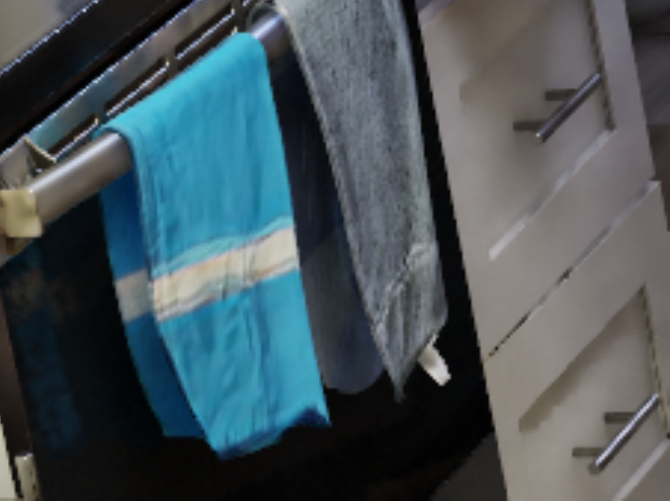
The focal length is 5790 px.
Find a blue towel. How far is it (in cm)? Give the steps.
Location: (182, 247)
Endpoints: (174, 77), (238, 455)
Size in the image = √((238 − 174)² + (455 − 77)²) = 383 px
Actual size ≈ 27.5 cm
Distance = focal length × actual size ÷ size in the image = 5790 × 27.5 ÷ 383 = 415.7 cm
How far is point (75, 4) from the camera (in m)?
4.12
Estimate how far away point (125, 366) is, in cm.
414.0
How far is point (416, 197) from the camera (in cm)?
439.9
